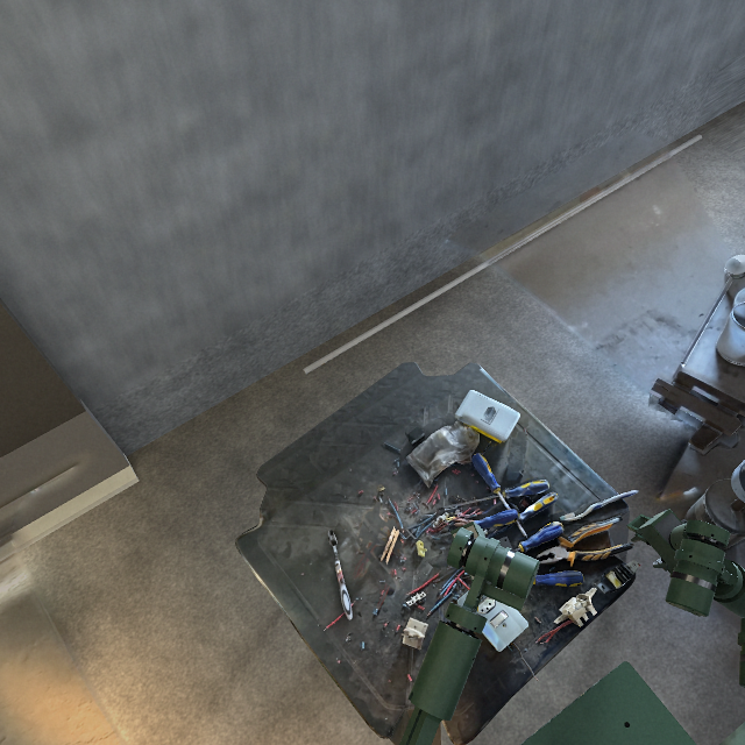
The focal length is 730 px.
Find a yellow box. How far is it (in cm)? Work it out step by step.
Position in the image: (497, 414)
Endpoints: (460, 403), (513, 429)
Size in pixels = sqrt((513 - 460)**2 + (429 - 403)**2) = 59 px
True size ~ 12.3 cm
Distance = focal length * true size / size in pixels = 730 * 12.3 / 59 = 152.2 cm
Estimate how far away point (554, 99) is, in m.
2.325
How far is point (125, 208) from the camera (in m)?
1.675
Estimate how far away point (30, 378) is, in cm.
180.6
